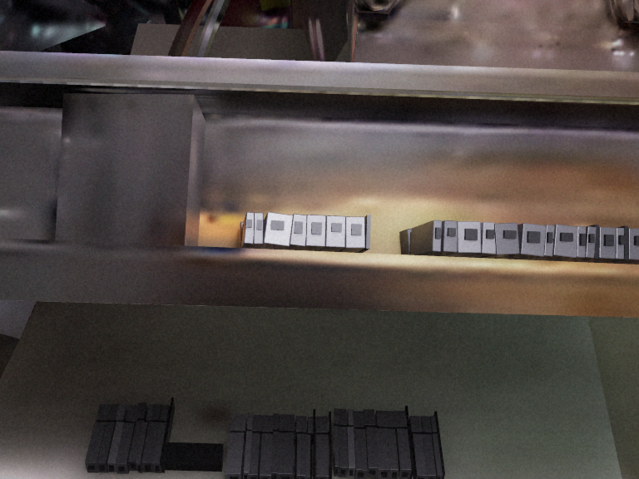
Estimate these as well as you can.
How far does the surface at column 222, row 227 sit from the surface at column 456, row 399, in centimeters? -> 14.9cm
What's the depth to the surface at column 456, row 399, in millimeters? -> 286mm
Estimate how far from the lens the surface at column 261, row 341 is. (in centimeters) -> 30.2cm
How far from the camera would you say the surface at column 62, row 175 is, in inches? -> 5.7in
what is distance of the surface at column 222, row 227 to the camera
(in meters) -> 0.167m
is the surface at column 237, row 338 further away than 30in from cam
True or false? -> false
